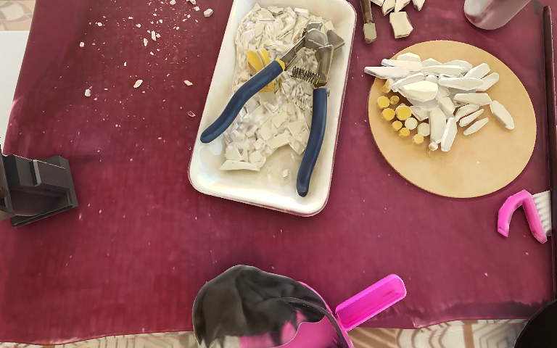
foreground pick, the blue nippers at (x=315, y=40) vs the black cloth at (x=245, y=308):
The black cloth
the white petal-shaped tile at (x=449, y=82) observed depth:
32.3 cm
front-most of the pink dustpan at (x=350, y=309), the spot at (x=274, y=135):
The pink dustpan at (x=350, y=309)
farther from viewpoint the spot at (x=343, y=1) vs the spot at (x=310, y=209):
The spot at (x=343, y=1)
